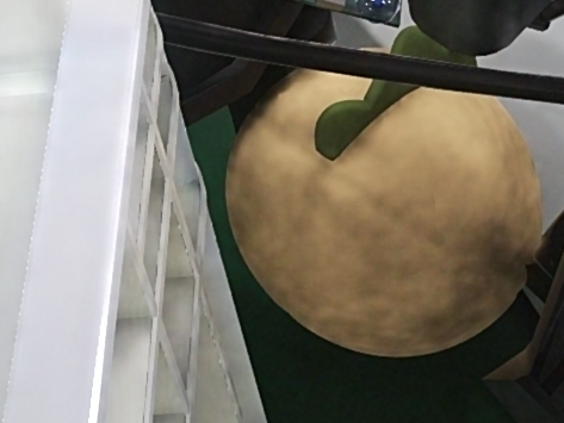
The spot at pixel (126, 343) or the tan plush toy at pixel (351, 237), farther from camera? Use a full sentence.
Given the spot at pixel (126, 343) and the tan plush toy at pixel (351, 237), the farther one from the lens is the tan plush toy at pixel (351, 237).

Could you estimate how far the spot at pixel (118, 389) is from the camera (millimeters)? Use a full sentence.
The estimated depth of the spot at pixel (118, 389) from the camera is 240 mm.

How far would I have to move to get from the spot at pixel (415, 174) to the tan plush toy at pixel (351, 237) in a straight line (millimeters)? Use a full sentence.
The spot at pixel (415, 174) and the tan plush toy at pixel (351, 237) sit about 22 mm from each other.

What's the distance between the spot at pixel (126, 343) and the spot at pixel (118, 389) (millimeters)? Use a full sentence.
The distance separating the spot at pixel (126, 343) and the spot at pixel (118, 389) is roughly 8 mm.

